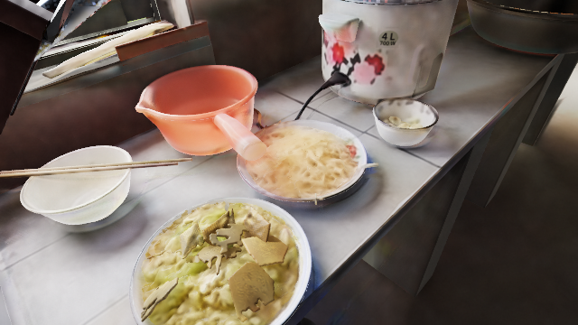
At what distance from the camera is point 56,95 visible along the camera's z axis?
477 mm

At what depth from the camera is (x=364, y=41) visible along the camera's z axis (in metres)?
0.54

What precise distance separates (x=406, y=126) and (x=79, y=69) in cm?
51.7

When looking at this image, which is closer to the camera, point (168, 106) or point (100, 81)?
point (100, 81)

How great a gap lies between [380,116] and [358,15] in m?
0.17

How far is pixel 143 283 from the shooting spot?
0.33 meters

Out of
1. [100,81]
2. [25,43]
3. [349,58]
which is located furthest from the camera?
[349,58]

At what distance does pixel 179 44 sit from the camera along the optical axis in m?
0.57

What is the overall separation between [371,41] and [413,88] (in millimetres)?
121

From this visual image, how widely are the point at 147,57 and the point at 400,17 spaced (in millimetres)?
411

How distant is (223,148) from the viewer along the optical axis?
0.52 metres

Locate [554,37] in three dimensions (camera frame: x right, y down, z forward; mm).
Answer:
(582, -275, 716)

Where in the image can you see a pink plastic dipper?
(192, 108)

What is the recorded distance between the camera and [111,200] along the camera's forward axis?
1.326ft

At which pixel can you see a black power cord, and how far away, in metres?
[337,78], 0.592 metres

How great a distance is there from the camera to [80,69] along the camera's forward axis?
0.50 metres

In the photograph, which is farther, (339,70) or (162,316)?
(339,70)

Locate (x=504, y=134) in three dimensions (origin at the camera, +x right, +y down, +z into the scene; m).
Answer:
(0.765, -0.098, 1.159)

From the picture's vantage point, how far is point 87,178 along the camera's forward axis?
0.47 metres
